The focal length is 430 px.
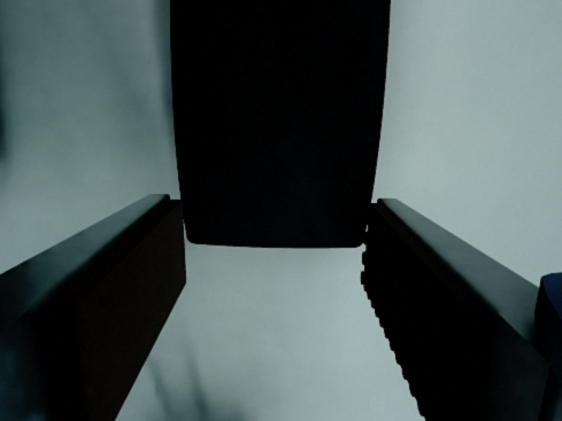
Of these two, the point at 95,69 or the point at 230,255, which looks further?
the point at 230,255

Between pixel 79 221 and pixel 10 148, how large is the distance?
0.03 metres

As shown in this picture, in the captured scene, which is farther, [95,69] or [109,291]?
[95,69]

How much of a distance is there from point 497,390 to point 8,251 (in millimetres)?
167

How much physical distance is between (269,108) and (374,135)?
0.082 ft

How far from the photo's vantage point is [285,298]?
0.559 ft

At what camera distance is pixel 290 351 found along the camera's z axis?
7.38 inches

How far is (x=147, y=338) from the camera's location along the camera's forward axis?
0.232 ft

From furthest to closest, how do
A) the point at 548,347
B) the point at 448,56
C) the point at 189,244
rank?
1. the point at 189,244
2. the point at 448,56
3. the point at 548,347

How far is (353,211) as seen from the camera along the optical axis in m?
0.11

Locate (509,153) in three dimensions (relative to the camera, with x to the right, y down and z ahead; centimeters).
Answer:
(7.3, -1.8, 13.6)

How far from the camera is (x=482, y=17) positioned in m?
0.12

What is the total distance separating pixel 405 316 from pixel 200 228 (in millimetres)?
62

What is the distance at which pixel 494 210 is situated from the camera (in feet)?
0.48

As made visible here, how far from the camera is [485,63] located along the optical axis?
0.12m

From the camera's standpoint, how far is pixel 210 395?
8.05 inches

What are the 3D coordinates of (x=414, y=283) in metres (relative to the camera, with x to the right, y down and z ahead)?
(0.019, 0.010, 0.060)

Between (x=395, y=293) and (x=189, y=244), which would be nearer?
(x=395, y=293)

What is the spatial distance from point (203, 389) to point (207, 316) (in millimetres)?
50

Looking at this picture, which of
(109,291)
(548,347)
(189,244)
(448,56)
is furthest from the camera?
(189,244)

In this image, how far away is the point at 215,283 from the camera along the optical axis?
166mm

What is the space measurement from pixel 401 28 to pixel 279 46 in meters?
0.04

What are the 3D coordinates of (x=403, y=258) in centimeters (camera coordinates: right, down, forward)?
(1.9, 0.8, 6.7)
